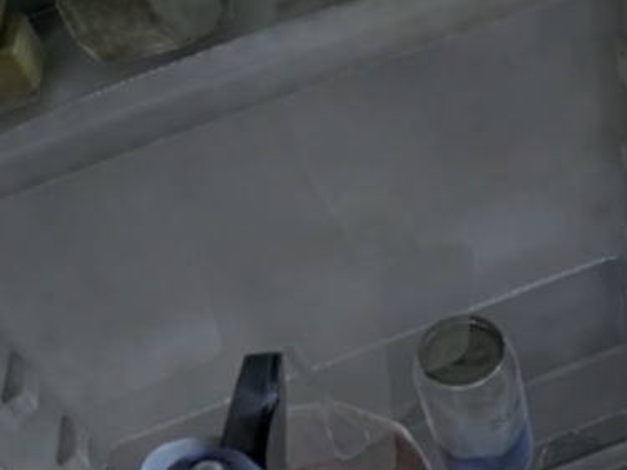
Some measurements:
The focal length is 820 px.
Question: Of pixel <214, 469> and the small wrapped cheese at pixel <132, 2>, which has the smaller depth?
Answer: pixel <214, 469>

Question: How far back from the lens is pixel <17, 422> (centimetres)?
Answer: 46.5

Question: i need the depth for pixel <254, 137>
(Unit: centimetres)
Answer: 43.3

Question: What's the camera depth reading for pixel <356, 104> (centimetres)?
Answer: 43.3

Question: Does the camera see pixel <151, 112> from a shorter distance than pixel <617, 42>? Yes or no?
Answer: Yes.

